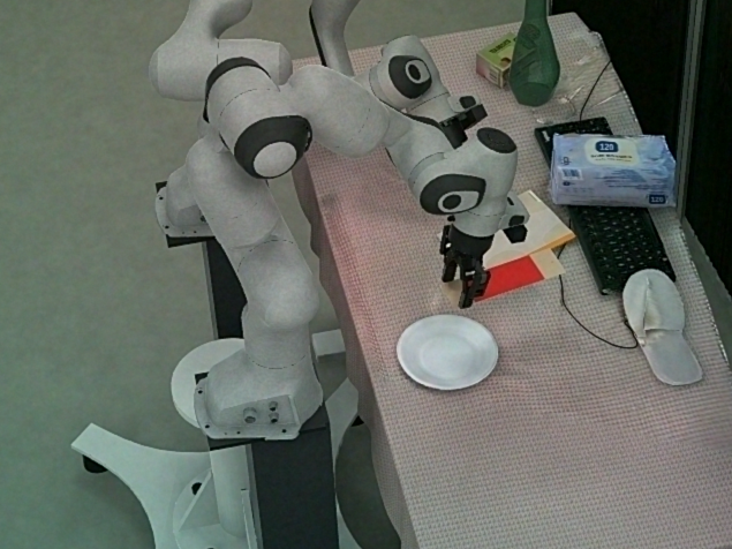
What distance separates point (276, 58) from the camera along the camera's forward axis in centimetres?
373.6

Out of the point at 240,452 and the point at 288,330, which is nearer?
the point at 288,330

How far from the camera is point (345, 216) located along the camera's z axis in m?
3.993

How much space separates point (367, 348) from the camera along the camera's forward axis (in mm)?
3761

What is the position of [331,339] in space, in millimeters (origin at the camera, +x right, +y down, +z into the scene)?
(-77, 145, 4726)

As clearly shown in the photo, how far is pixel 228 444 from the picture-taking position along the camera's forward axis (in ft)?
11.853

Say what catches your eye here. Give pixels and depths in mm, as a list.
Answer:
- white slipper [655,301]: 3791 mm
- black keyboard [634,232]: 3912 mm
- red bookmark [537,272]: 3697 mm
- white plate [448,358]: 3736 mm
- green translucent container [531,68]: 4110 mm

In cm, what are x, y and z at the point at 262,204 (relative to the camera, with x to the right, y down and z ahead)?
(-16.1, -10.8, 328.2)

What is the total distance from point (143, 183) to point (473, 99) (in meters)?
1.404

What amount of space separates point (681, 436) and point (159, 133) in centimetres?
206.3

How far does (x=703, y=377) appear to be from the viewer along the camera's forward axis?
3.688 metres

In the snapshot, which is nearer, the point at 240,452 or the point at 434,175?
the point at 434,175

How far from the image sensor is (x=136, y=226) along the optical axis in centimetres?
503.9

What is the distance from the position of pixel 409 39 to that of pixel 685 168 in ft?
3.354

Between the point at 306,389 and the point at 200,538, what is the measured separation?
0.771m

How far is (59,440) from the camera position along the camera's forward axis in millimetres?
4592

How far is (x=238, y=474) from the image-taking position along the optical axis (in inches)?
161.95

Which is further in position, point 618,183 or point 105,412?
point 105,412
